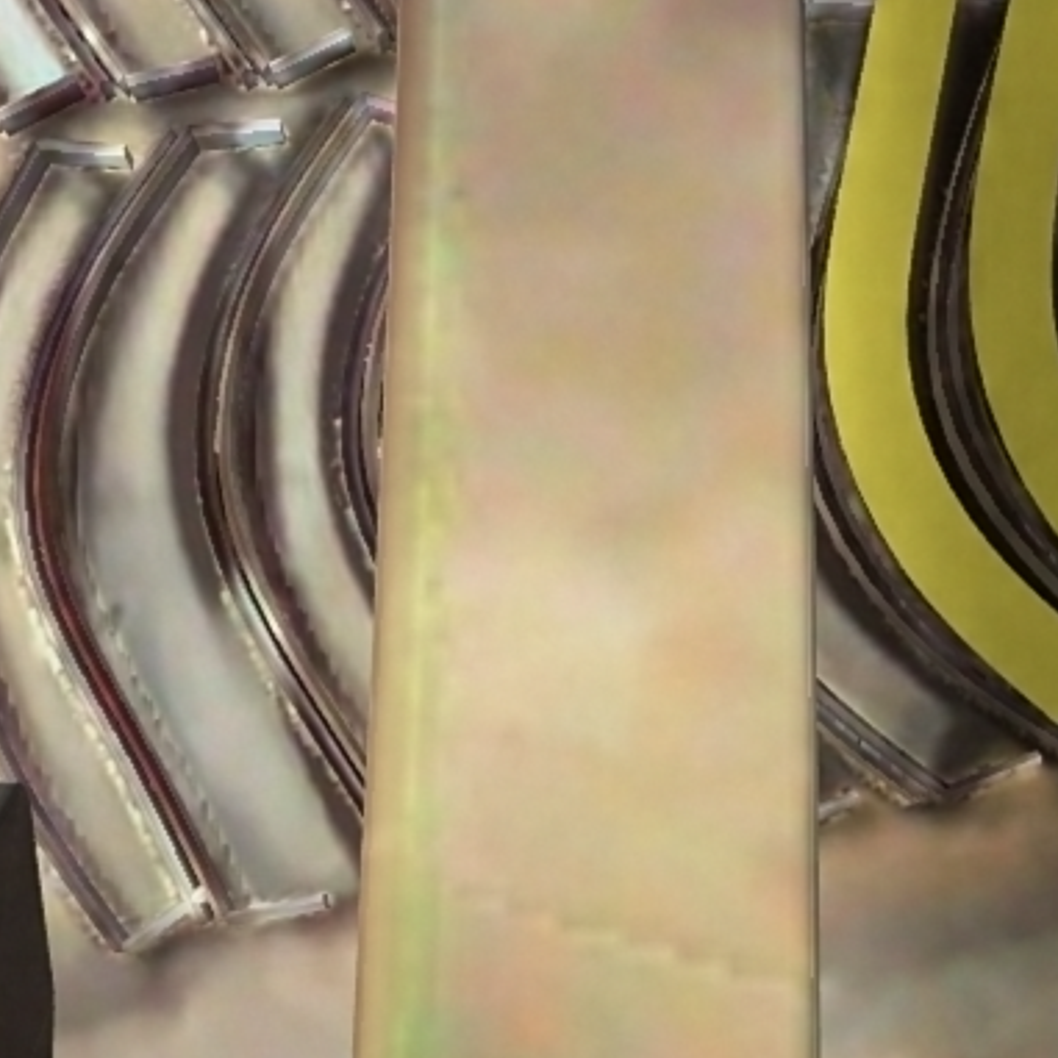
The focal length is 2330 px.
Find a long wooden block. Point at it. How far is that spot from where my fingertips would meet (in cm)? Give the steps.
Where the fingertips would meet: at (645, 896), depth ≈ 9.7 cm
Long wooden block: at (567, 1028), depth ≈ 12.3 cm
Forward = object depth − fingertip depth = 12.3 − 9.7 = 2.6 cm
Right of the fingertips ≈ -0.3 cm
Down from the fingertips ≈ 1.5 cm
Total distance = √(forward² + right² + down²) = √(2.6² + (-0.3)² + 1.5²) = 3.0 cm
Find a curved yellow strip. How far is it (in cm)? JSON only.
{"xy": [1042, 384], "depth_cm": 25.0}
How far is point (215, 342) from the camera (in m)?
0.25
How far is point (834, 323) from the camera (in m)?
0.25
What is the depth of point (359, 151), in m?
0.27
